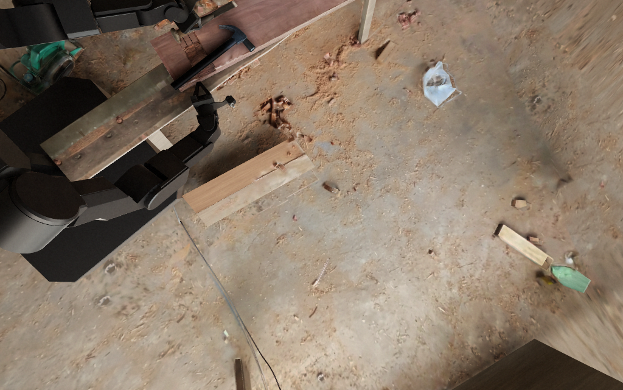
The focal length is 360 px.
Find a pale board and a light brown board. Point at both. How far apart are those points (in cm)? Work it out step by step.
Pale board: pixel (232, 203), depth ≈ 163.1 cm
Light brown board: pixel (238, 178), depth ≈ 163.7 cm
Difference in the image plane ≈ 11.5 cm
Depth difference = 163.7 − 163.1 = 0.6 cm
Total distance = √(difference in the image plane² + depth difference²) = √(11.5² + 0.6²) = 11.5 cm
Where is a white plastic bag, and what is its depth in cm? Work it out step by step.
Position in the image: (437, 77)
Edge pixels: (427, 71), (449, 96)
Apparent size = √((449 − 427)² + (96 − 71)²) = 33 px
Physical size ≈ 17.7 cm
Depth = focal length × physical size ÷ apparent size = 360 × 17.7 ÷ 33 = 193.1 cm
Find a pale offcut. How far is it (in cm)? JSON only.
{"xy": [508, 233], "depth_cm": 203.3}
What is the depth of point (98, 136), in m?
1.226
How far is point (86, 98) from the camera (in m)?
1.376
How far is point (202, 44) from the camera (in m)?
1.249
